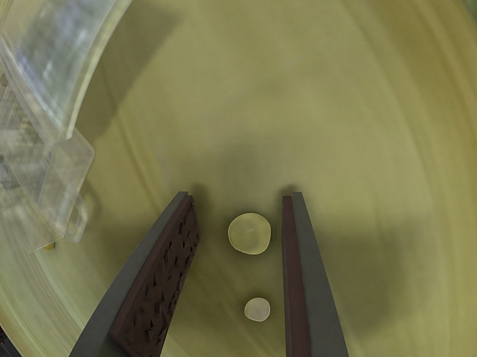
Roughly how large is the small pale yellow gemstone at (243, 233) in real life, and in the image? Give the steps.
Physical span ≈ 1.6 cm
Edges: (228, 233), (270, 233)
Span in pixels = 270 - 228 = 42 px
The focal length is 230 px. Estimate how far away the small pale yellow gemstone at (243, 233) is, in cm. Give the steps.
Distance = focal length × physical span / span in pixels = 230 × 1.6 / 42 = 8.8 cm
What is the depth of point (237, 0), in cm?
8.0
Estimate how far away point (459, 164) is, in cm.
9.0
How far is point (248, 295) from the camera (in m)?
0.098
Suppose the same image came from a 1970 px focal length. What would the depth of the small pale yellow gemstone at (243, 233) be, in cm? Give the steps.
Distance = focal length × physical span / span in pixels = 1970 × 1.6 / 42 = 75.0 cm
